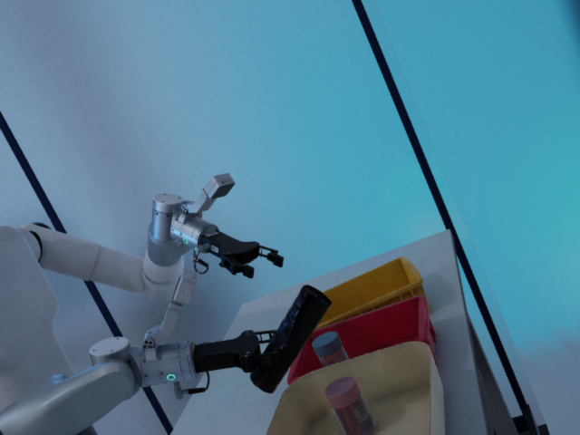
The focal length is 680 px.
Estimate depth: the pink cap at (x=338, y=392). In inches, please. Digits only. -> 39.0
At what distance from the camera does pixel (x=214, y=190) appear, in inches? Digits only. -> 47.1
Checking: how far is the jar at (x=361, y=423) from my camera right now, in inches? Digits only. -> 39.2
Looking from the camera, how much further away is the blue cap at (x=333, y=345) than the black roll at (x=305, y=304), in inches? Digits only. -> 7.4
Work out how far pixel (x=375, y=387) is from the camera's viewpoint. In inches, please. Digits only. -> 42.8
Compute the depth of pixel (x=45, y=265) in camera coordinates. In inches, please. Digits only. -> 59.5
